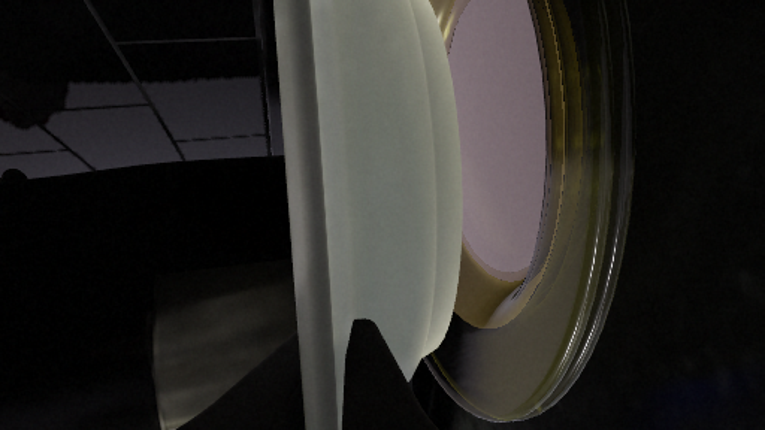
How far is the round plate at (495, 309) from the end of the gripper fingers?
4.9 inches
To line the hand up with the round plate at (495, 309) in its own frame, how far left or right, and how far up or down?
right 2.0 inches and down 2.4 inches
